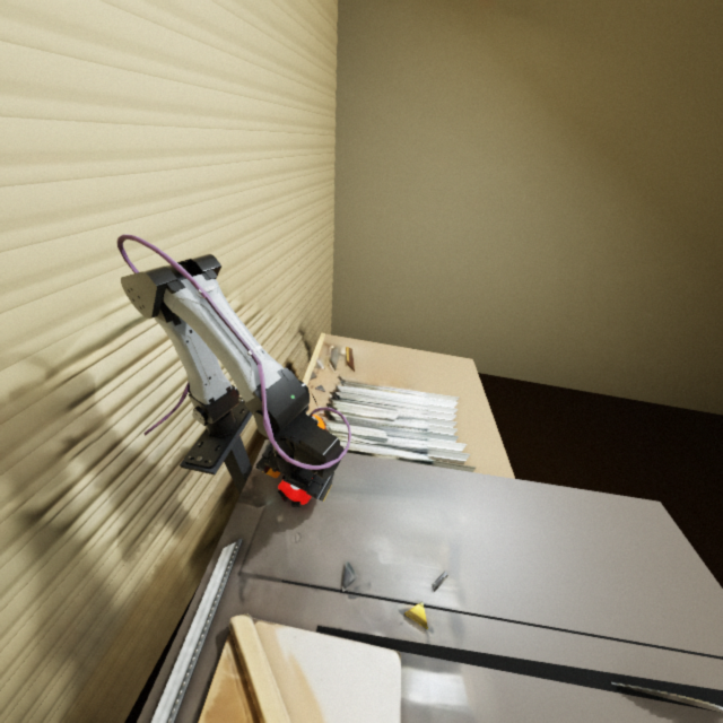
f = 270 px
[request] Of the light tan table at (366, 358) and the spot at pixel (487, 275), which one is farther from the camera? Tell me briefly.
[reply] The spot at pixel (487, 275) is deeper.
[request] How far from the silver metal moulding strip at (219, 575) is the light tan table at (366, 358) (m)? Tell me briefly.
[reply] Just about 0.71 metres.
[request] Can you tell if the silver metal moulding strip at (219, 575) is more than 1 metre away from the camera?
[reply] No.
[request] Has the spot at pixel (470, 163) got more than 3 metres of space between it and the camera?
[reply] No.
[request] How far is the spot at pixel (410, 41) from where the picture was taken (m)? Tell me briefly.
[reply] Approximately 1.29 metres.
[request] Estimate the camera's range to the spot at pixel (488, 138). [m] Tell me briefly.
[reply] Roughly 1.46 metres from the viewpoint.
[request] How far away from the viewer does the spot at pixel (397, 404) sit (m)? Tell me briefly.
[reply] Close to 0.81 metres.
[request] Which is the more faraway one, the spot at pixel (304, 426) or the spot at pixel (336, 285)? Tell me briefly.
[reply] The spot at pixel (336, 285) lies farther out.
